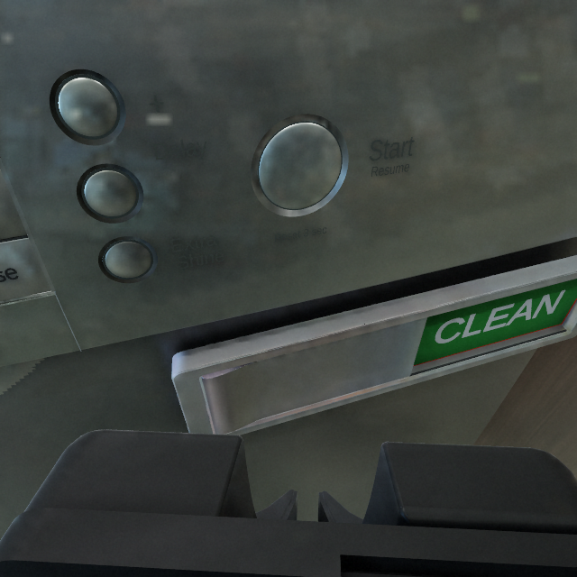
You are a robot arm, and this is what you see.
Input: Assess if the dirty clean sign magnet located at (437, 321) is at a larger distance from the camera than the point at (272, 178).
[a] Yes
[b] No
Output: a
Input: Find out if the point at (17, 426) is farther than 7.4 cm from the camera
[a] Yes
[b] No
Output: a
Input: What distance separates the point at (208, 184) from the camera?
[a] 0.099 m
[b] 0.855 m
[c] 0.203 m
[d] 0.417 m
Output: a
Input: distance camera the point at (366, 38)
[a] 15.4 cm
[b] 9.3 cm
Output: b
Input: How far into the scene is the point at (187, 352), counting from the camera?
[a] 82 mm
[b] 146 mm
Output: b
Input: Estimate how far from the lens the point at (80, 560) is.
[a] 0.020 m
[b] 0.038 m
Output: b
